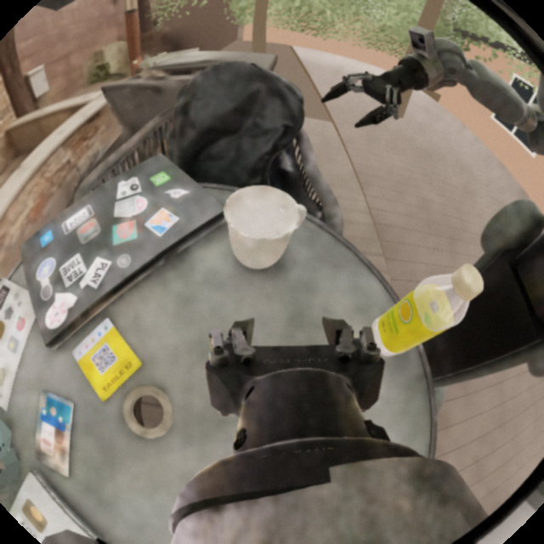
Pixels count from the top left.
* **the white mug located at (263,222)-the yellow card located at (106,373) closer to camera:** The yellow card.
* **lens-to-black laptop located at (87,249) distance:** 12.4 in.
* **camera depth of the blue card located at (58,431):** 7.5 in.
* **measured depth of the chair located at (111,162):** 20.0 in.
